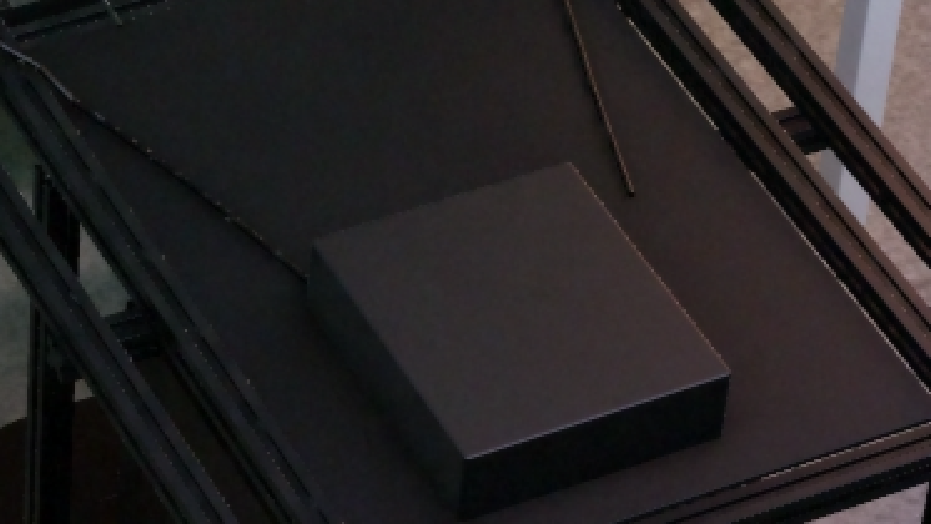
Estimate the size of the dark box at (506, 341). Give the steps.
True span ≈ 24.5 cm
Edge pixels: (364, 388), (667, 289)
Span in the image = √((667 - 364)² + (388 - 289)²) = 319 px
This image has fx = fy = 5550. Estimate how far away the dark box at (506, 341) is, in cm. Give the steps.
Distance = focal length × true span / span in the image = 5550 × 24.5 / 319 = 426.3 cm
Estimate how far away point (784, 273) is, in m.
4.385
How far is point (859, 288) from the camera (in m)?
4.369
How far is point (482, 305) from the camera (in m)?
4.246
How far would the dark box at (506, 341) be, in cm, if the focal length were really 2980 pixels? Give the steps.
Distance = focal length × true span / span in the image = 2980 × 24.5 / 319 = 228.9 cm
